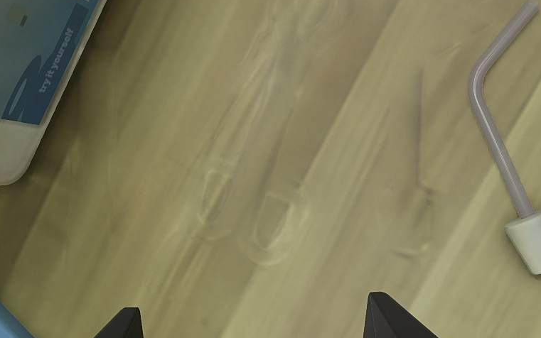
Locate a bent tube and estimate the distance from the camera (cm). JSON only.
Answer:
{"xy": [480, 70], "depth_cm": 30.4}

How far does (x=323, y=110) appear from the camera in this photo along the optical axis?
0.331m

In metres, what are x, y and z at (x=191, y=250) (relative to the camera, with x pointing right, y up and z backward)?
(-0.046, -0.047, -0.347)

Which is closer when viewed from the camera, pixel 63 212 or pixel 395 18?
pixel 395 18

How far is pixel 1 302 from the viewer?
38.0cm

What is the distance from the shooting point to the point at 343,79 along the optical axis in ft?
1.079

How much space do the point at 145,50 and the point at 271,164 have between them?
0.105 m

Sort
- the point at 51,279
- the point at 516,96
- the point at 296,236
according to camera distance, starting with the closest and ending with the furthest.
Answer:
the point at 516,96, the point at 296,236, the point at 51,279

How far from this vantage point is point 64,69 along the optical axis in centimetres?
35.6

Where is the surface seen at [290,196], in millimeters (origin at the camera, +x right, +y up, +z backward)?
(11, -15, -333)

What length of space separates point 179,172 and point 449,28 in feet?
0.547

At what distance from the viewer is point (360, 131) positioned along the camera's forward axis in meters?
0.325

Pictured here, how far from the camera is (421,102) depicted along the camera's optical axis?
0.317 m

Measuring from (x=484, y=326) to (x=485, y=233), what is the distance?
0.047m

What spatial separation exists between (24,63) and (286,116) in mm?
144

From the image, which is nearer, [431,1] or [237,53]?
[431,1]

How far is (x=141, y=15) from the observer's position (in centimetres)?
36.4

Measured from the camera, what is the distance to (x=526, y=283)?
0.981 feet
